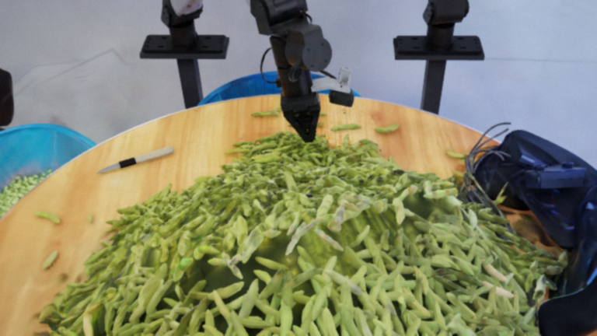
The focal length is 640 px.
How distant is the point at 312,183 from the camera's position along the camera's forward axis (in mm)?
951

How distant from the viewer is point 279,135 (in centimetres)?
131.0

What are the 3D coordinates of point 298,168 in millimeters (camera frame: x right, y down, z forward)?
(1, 1, 1037)

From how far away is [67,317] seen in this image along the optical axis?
1.034 meters

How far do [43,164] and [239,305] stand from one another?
105.0cm

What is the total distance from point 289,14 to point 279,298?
518 millimetres

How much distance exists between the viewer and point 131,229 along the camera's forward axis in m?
1.123

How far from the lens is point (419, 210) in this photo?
932 millimetres

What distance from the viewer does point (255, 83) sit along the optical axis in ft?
5.215

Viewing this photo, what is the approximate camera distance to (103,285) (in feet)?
3.389

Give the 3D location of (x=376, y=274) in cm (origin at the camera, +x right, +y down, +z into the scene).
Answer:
(9.7, 13.3, 80.5)

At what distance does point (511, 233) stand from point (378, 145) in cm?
32.8

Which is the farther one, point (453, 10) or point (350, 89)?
point (453, 10)

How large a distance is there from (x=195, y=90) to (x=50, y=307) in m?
0.763

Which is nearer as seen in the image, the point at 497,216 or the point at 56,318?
the point at 56,318

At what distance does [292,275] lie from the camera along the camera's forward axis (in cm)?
77.6

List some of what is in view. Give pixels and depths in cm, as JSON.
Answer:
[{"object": "black headgear", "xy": [535, 188], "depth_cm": 116.3}, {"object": "small knife", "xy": [125, 164], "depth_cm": 129.2}]

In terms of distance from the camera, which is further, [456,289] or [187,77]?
[187,77]
